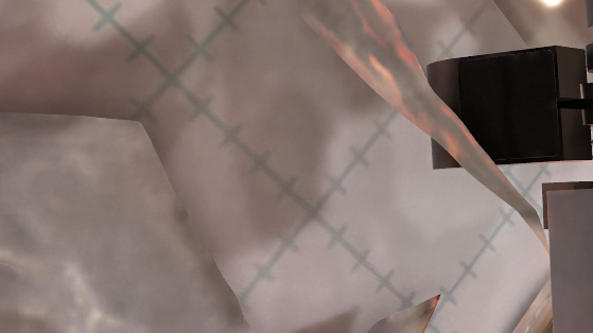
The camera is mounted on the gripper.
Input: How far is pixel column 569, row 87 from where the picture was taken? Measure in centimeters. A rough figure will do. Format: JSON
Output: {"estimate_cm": 13}
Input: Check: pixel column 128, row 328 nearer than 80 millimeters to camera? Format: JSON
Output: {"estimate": false}
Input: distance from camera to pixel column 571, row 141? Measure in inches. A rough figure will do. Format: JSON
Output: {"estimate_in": 5}
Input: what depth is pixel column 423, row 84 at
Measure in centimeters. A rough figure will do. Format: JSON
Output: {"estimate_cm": 11}
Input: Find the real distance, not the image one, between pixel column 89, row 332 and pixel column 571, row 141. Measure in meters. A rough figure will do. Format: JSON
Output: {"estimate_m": 0.10}
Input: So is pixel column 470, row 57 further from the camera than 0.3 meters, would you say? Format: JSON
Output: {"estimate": false}
